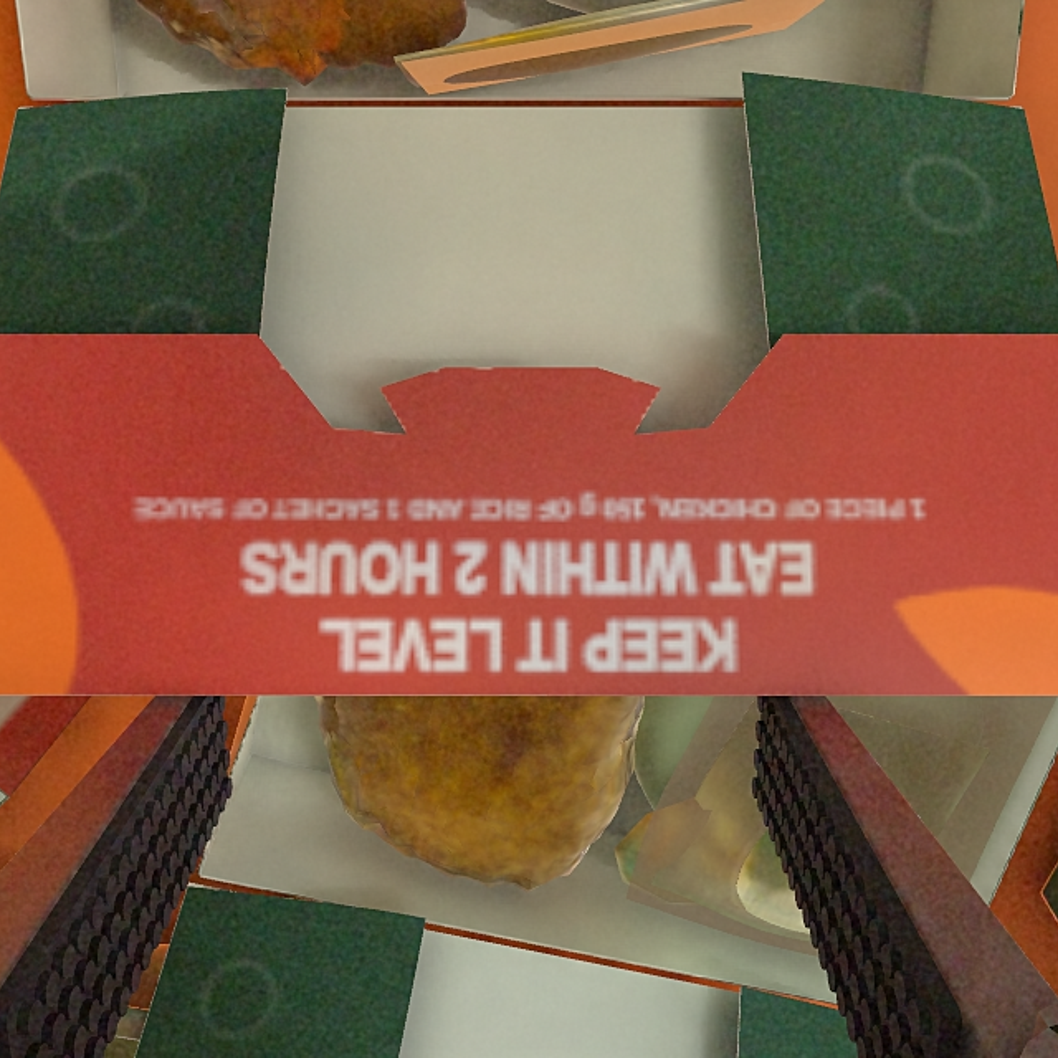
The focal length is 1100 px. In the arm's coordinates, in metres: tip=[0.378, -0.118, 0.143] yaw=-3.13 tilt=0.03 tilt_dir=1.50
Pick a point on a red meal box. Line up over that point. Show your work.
Red meal box: at (546, 364)
Where the gripper would land: (499, 575)
Error right in the picture ≈ 0.010 m
Error up in the picture ≈ 0.053 m
Picture right, in the arm's axes = (cos(yaw), sin(yaw)) = (cos(-3.13), sin(-3.13)) = (-1.000, -0.012)
Picture up, in the arm's axes = (-sin(yaw), cos(yaw)) = (0.012, -1.000)
Move = error right · picture right + error up · picture up = 0.010 · (-1.000, -0.012) + 0.053 · (0.012, -1.000) = (-0.009, -0.053) m
Goal = tip + move = (0.378, -0.118) + (-0.009, -0.053) = (0.369, -0.171) m
Distance to move = √((-0.009)² + (-0.053)²) = 0.054 m
Lined up to begin with (within 0.02 m)? 0.054 ≥ 0.02, so no
